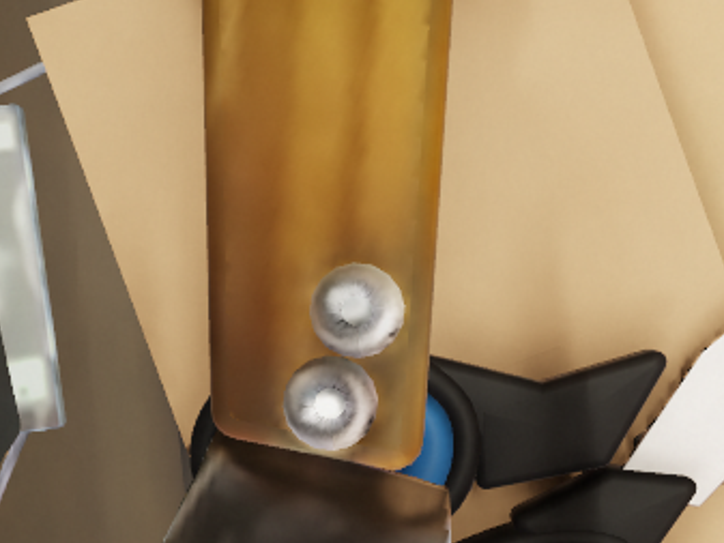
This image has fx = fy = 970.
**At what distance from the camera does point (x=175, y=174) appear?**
18.7 cm

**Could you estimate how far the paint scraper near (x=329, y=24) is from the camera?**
12.8 cm

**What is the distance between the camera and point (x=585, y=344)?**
18.2 cm

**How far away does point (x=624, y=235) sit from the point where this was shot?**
18.1 cm

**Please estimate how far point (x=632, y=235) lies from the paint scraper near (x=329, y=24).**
8.1 cm

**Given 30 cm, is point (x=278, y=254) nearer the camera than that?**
Yes

